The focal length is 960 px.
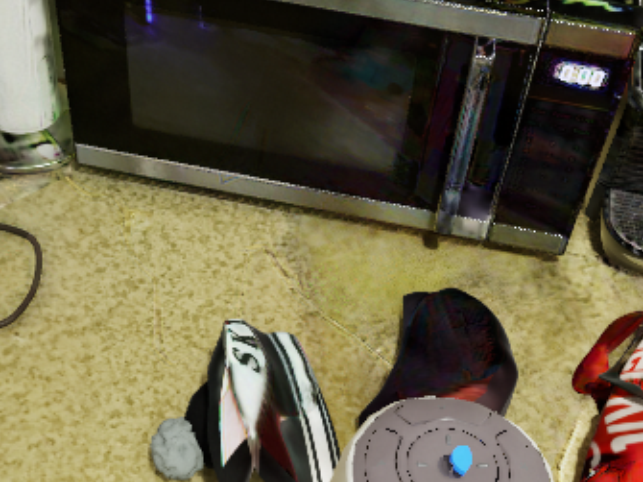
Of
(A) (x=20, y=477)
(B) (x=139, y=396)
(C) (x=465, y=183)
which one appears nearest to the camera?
(A) (x=20, y=477)

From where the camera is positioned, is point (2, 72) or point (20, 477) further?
point (2, 72)

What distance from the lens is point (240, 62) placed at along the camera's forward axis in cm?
86.0

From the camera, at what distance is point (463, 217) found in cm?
94.7

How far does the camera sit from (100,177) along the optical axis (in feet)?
3.338

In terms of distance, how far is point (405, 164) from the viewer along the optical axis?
2.990 ft

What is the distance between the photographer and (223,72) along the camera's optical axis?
2.862ft

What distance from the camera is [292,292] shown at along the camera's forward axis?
0.931 m

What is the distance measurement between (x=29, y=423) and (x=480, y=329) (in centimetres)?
39.3

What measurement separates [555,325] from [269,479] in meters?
0.336

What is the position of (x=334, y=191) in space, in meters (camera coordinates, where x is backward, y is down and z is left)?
(-0.955, -0.050, -0.013)

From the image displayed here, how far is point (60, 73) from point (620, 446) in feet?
2.322

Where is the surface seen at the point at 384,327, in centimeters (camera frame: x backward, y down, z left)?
(-91.2, 8.0, -5.9)

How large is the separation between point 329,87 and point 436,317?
0.229m

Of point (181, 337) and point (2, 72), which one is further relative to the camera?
point (2, 72)

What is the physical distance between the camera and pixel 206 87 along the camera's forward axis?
0.890 metres

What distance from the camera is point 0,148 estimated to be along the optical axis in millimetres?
1011

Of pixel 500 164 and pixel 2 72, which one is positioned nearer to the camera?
pixel 500 164

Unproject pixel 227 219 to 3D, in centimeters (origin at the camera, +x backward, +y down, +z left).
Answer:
(-98.9, -2.2, 9.7)

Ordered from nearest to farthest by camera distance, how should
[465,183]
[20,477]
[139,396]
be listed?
[20,477], [139,396], [465,183]

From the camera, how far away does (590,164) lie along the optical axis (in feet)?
2.851

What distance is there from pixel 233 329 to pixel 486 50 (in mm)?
305

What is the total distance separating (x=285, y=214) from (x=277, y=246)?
46 millimetres
